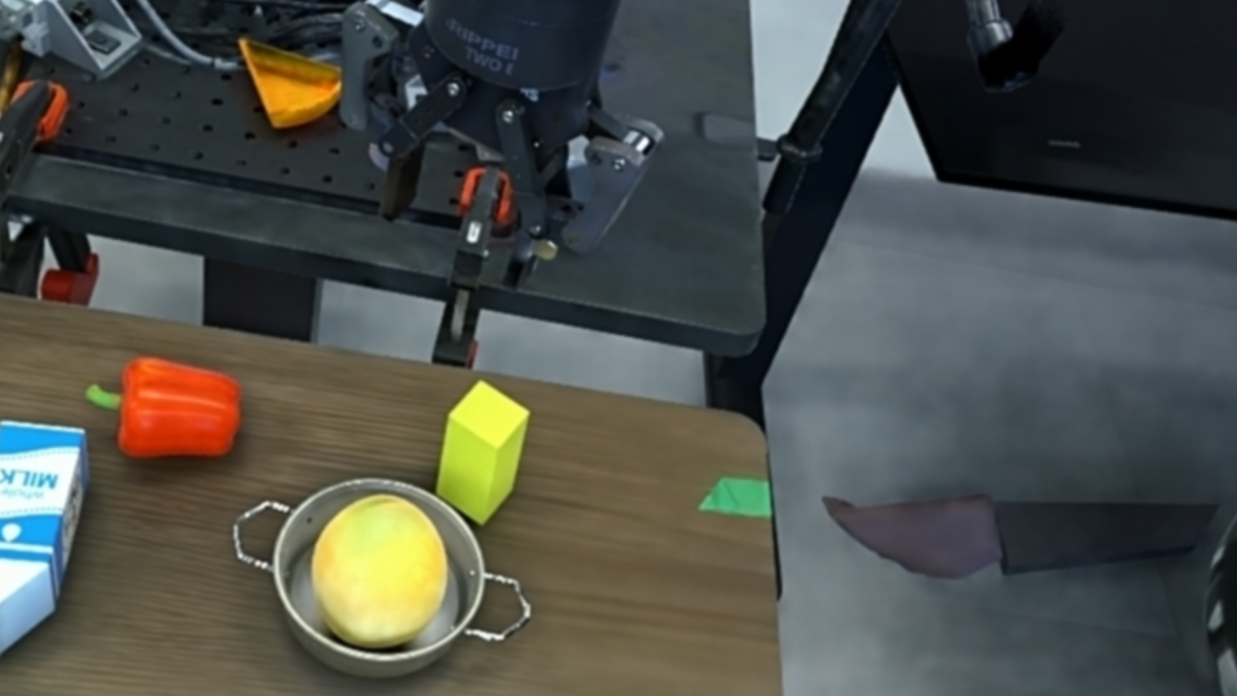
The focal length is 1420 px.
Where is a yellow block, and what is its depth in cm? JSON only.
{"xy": [473, 425], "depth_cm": 69.4}
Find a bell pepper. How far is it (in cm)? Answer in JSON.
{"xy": [157, 414], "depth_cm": 69.1}
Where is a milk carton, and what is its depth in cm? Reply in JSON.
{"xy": [38, 524], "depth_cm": 63.6}
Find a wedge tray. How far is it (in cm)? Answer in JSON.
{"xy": [286, 86], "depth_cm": 88.4}
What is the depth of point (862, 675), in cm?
154.2
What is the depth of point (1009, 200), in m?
2.173
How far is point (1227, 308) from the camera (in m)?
2.096
